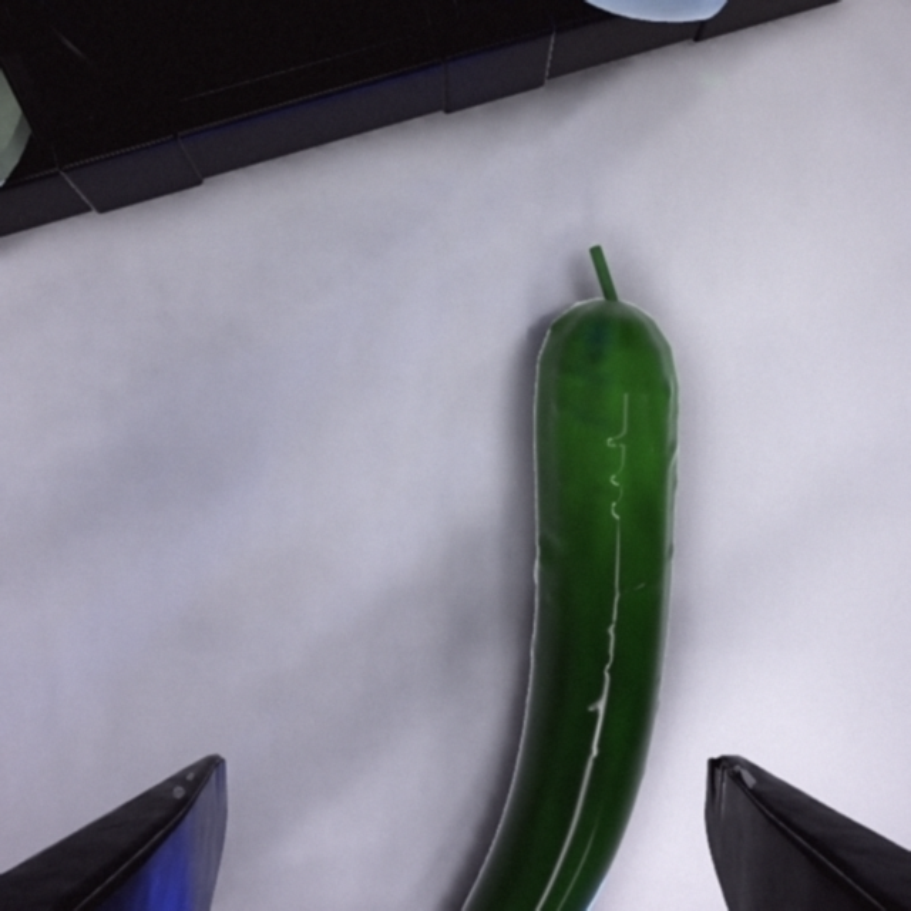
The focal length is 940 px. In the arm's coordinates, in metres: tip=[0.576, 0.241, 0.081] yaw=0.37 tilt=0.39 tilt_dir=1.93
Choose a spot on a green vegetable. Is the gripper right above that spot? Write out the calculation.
Green vegetable: at (614, 422)
Spot straight below the gripper: (461, 736)
Offset right in the image ≈ 0.029 m
Offset up in the image ≈ 0.060 m
Image right, in the arm's axes = (cos(yaw), sin(yaw)) = (cos(0.37), sin(0.37)) = (0.932, 0.362)
Image up, in the arm's axes = (-sin(yaw), cos(yaw)) = (-0.362, 0.932)
Move = offset right * image right + offset up * image up = 0.029 * (0.932, 0.362) + 0.060 * (-0.362, 0.932) = (0.005, 0.066) m
Goal = tip + move = (0.576, 0.241) + (0.005, 0.066) = (0.581, 0.307) m
Distance to move = sqrt(0.005^2 + 0.066^2) = 0.066 m
Lined up (within 0.02 m)? 0.066 >= 0.02, so no
